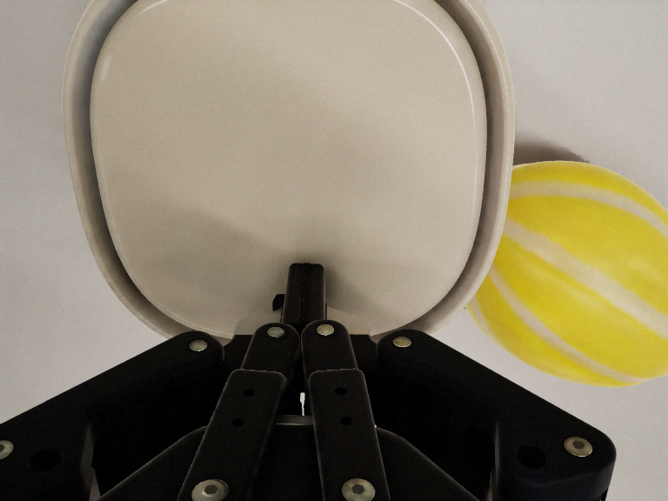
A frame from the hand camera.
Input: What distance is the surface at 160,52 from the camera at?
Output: ~18.2 cm
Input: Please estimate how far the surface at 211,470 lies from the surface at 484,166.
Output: ~12.1 cm
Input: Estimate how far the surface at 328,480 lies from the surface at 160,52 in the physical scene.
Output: ~12.2 cm
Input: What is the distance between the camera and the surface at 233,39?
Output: ~18.1 cm
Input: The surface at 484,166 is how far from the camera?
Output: ~20.0 cm
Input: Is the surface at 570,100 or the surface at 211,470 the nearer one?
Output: the surface at 211,470
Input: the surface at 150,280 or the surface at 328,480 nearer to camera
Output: the surface at 328,480
